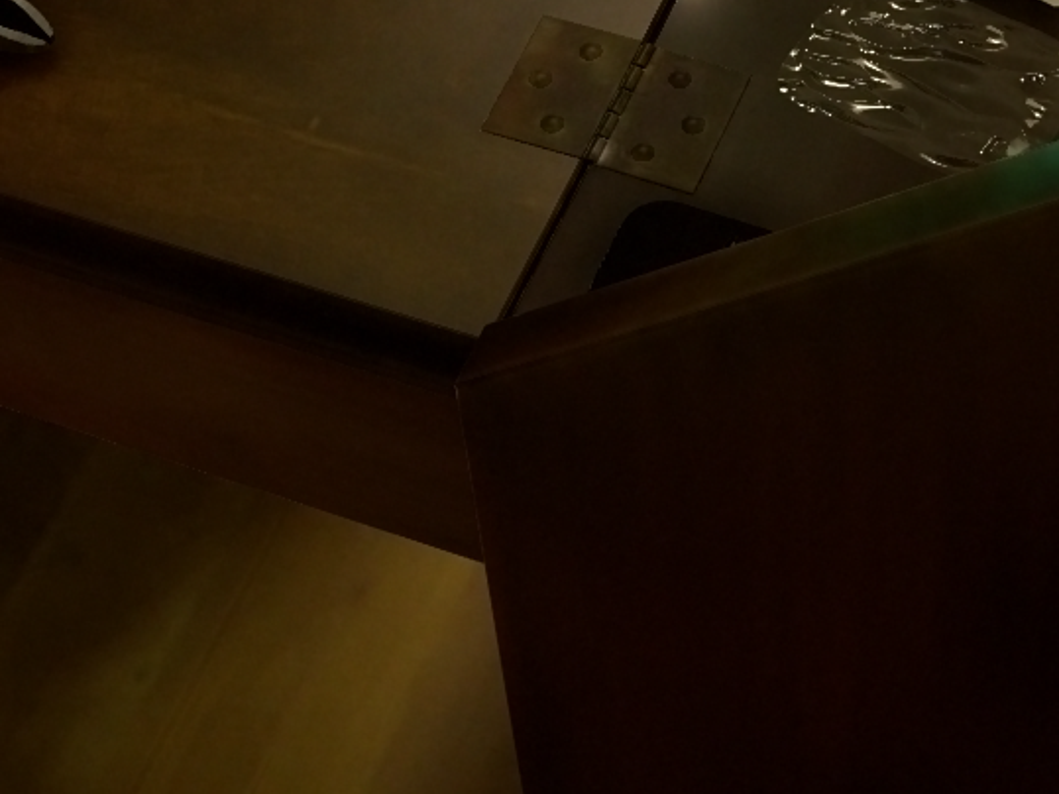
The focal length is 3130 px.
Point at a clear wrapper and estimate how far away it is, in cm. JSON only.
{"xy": [987, 71], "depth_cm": 82.8}
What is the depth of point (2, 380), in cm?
92.8
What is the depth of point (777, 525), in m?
0.75
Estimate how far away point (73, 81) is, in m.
0.85
